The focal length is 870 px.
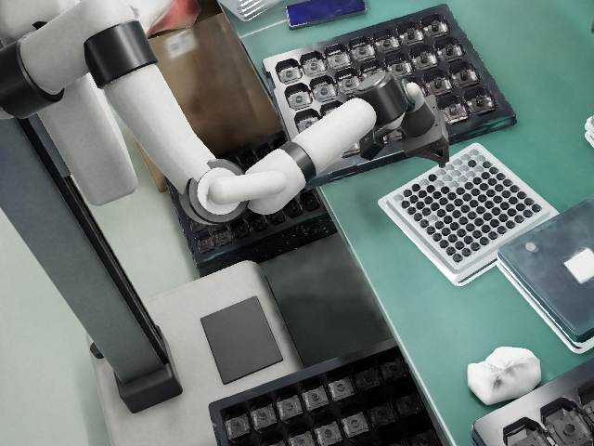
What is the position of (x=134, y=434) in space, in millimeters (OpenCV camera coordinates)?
(-367, 476, 1964)

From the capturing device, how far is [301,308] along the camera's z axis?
233.0cm

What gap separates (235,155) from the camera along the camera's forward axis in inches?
102.07

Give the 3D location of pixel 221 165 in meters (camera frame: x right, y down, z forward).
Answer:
(-0.101, -0.076, 1.165)

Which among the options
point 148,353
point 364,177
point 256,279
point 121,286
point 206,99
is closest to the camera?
point 364,177

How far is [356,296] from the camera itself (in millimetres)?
2323

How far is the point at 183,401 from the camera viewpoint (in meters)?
1.993

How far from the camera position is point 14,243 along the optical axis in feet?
8.729

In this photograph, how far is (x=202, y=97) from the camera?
247.1 centimetres

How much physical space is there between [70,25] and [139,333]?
0.866 meters

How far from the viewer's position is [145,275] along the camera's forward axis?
8.184ft

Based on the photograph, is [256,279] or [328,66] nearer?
[328,66]

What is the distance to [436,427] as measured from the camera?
5.137ft

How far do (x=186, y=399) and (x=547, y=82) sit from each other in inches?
41.28

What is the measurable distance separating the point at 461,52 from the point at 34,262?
1.483 m

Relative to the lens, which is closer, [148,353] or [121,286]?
[121,286]

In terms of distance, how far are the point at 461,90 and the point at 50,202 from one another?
0.778 meters
